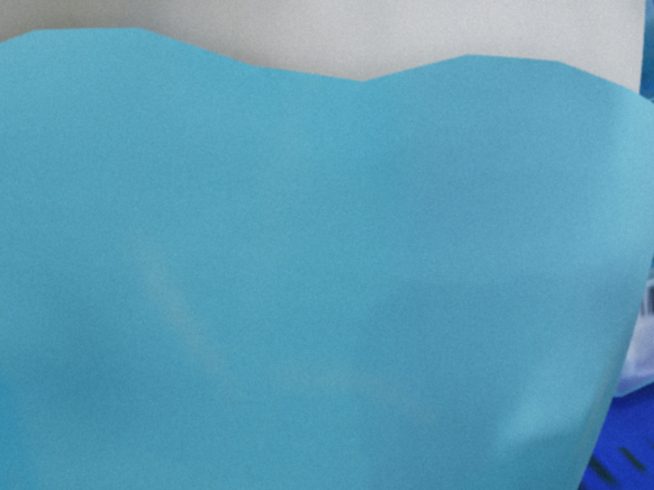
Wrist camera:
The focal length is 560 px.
Please tell me the depth of the blue tissue packet at x=324, y=382 as seen from the camera. Tell me briefly.

About 1.5 inches.

What's the distance to the spot at pixel x=634, y=250 from the camera position? Tell me briefly.

It's roughly 1.5 inches from the lens.

depth from camera for the spot at pixel x=90, y=180
Tell me briefly.

Roughly 1.2 inches from the viewpoint.

Under 0.7 inches from the camera, the spot at pixel x=66, y=111? Return a boolean.

False

What's the camera depth reading for the spot at pixel x=118, y=336? Tell me briefly.

1.4 inches, roughly.

What's the as-the-crow-flies distance from the blue tissue packet at x=324, y=382 to the spot at pixel x=3, y=272? Tell me briefly.

I get 0.9 inches.

Can you tell how far the spot at pixel x=96, y=422 is from the camera? Tell me briefly.

Roughly 1.4 inches.

Work out how far the spot at pixel x=3, y=272 is from the camera's viewpoint. Tell me briefly.

1.3 inches.

